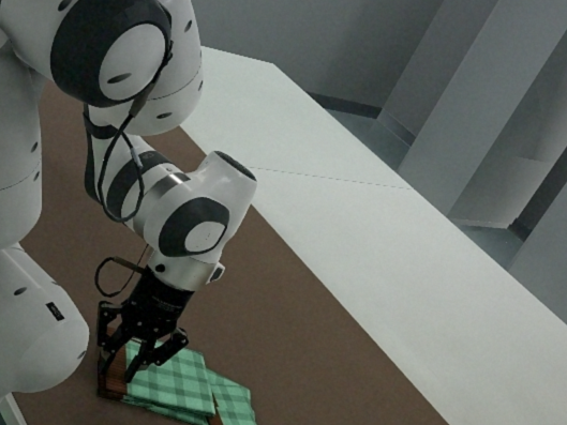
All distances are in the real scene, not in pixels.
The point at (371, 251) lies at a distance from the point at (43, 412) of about 113 centimeters.
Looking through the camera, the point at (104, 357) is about 121 centimeters away.
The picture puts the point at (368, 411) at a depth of 150 centimeters.
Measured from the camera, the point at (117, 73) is 68 centimeters away.
